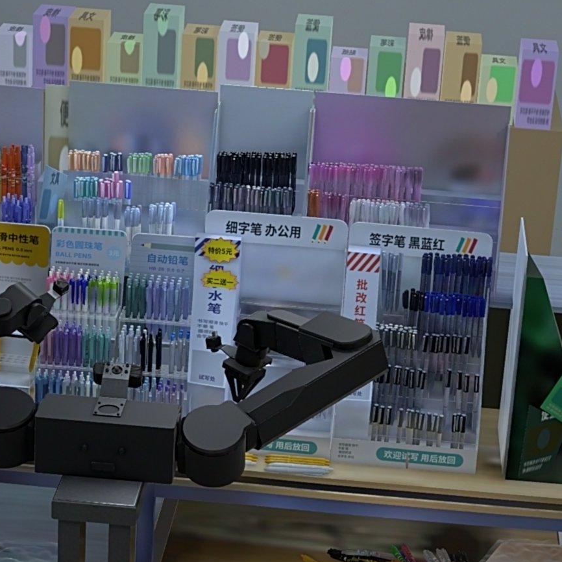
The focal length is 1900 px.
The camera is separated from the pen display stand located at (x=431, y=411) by four hundred twenty-three centimetres.
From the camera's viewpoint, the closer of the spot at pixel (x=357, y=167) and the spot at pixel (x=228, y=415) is the spot at pixel (x=228, y=415).
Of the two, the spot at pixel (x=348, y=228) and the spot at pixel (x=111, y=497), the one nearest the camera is the spot at pixel (x=111, y=497).
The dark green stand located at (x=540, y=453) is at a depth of four hundred fourteen centimetres.
